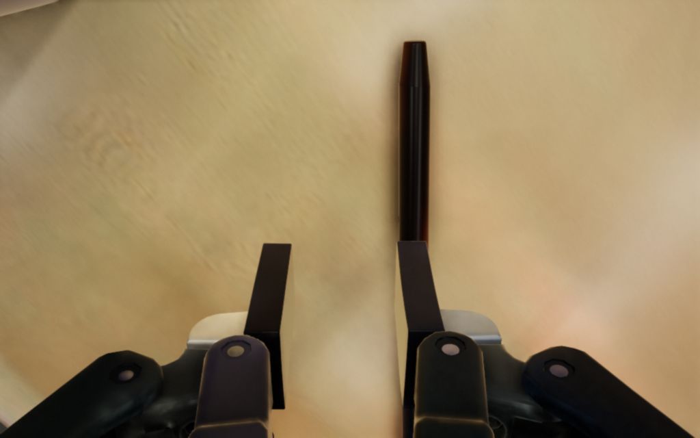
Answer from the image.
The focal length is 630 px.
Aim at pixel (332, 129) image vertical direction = Up
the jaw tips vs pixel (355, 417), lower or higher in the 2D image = Higher
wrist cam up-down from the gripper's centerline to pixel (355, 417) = Down: 94 mm
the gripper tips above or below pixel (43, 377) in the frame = Above
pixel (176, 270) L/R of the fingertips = Left
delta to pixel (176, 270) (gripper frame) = Left: 60 mm, then down: 32 mm, then forward: 51 mm
